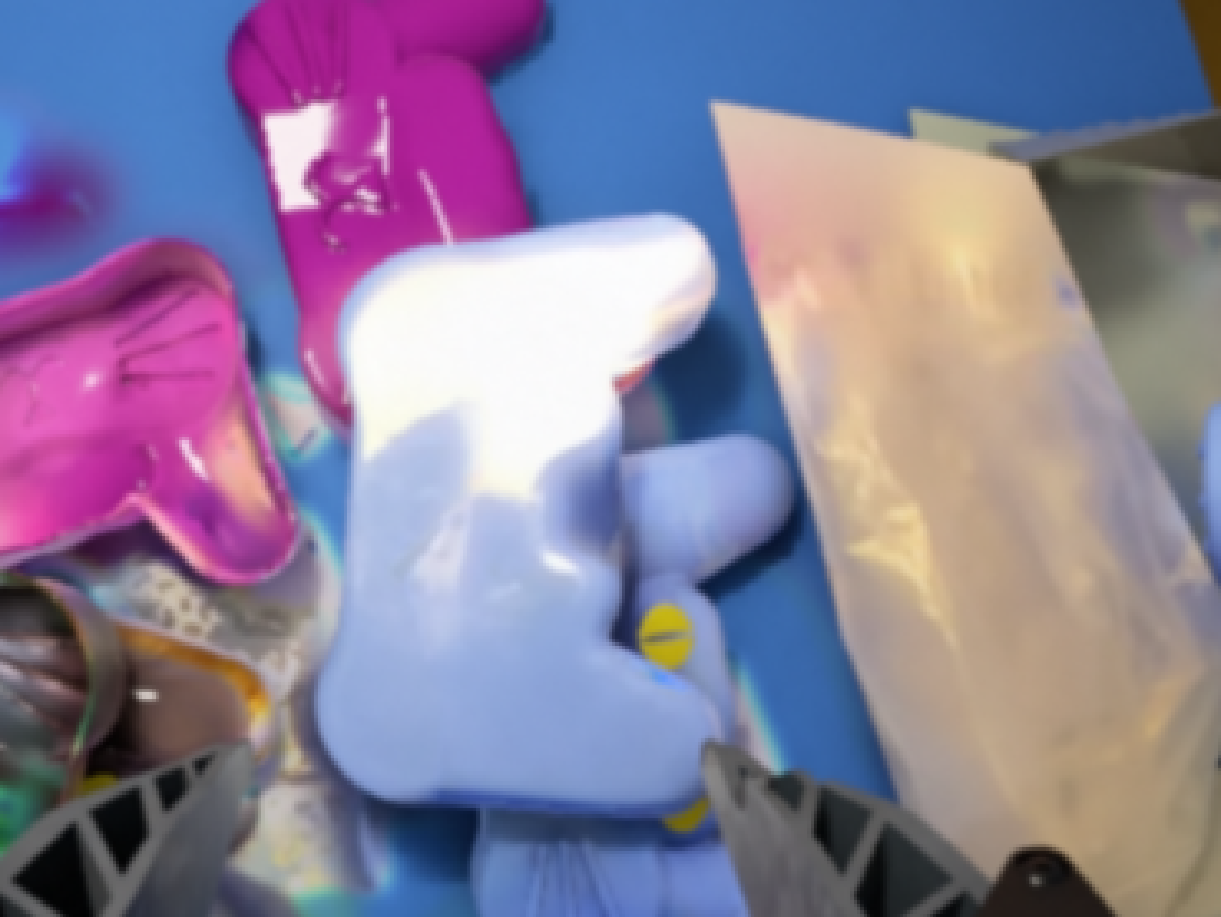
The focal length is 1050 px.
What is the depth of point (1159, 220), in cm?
26.4
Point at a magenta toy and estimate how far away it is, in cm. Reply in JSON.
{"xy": [153, 342], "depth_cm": 25.4}
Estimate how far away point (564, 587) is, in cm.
20.1
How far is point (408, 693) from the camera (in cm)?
19.8
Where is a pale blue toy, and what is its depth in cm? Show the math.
Pixel: (448, 660)
Edges: (509, 235), (521, 810)
Size in the image = √((521 − 509)² + (810 − 235)²) = 575 px
True size ≈ 11.5 cm
Depth = focal length × true size ÷ size in the image = 1050 × 11.5 ÷ 575 = 21.0 cm
